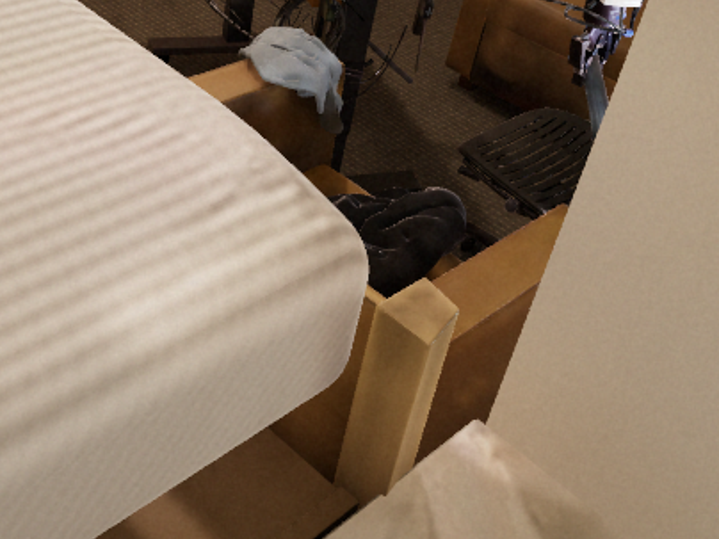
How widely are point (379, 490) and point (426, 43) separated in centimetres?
277.9

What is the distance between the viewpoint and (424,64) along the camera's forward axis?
3.54 meters

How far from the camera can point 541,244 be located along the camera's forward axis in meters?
1.68

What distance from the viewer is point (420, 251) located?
1.78 metres

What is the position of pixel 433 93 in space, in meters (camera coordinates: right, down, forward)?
(0.252, -0.601, 3.399)

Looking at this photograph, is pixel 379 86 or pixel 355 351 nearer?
pixel 355 351

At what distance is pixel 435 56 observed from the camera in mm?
3611

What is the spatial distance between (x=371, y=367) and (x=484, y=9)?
2.39 metres

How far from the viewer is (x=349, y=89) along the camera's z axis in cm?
249.6

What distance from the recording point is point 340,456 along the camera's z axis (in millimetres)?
1152

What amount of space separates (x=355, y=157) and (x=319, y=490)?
1948mm

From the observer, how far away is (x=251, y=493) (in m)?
1.14

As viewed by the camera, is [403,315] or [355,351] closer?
[403,315]

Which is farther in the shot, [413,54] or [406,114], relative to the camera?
[413,54]

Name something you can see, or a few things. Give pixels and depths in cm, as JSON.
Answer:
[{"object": "chair", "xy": [597, 93], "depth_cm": 183.8}]

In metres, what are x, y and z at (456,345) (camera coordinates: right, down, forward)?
(0.143, 0.113, 1.475)

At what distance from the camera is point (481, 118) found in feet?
10.92

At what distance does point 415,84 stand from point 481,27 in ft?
1.02
